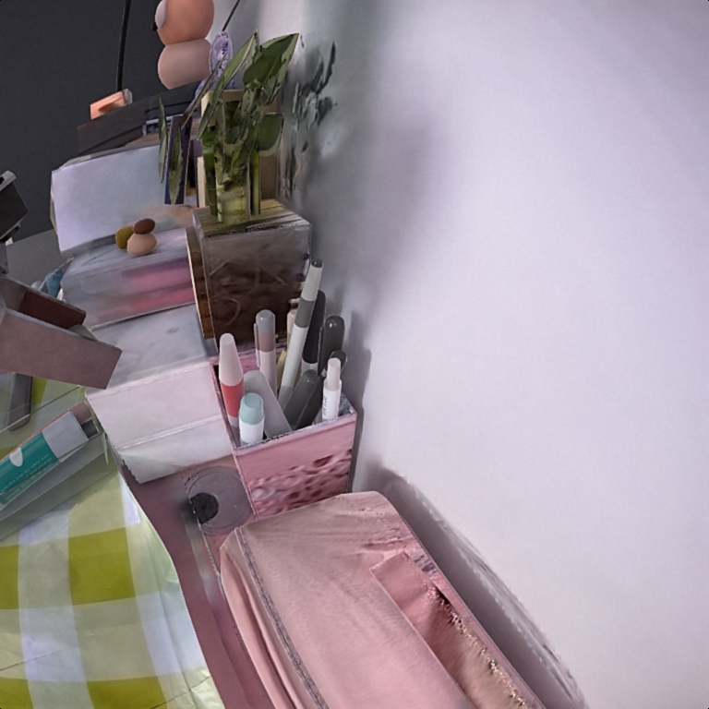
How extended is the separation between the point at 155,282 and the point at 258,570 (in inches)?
7.85

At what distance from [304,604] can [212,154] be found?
8.53 inches

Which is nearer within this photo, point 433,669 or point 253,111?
point 433,669

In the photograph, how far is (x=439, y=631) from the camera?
8.4 cm

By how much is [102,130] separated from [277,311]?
21.7 cm

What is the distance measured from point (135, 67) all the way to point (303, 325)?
2036 mm

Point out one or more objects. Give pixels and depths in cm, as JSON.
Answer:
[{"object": "pen", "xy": [263, 337], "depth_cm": 16.5}, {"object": "small olive-yellow ornament", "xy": [128, 238], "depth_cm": 20.7}]

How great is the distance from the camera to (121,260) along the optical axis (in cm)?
19.6

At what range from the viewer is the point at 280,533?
0.400 feet

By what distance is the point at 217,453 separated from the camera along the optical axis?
0.243 meters

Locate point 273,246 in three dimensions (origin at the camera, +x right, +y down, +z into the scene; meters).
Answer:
(-0.042, -0.056, 0.169)

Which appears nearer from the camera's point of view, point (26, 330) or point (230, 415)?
point (26, 330)

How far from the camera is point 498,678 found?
0.068 meters

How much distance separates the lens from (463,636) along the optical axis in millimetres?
82

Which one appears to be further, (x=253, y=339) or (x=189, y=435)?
(x=189, y=435)

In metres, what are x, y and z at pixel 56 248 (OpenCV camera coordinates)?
(-1.178, -0.418, 0.960)

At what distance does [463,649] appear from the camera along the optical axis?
0.078 m

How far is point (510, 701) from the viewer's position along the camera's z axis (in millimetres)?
61
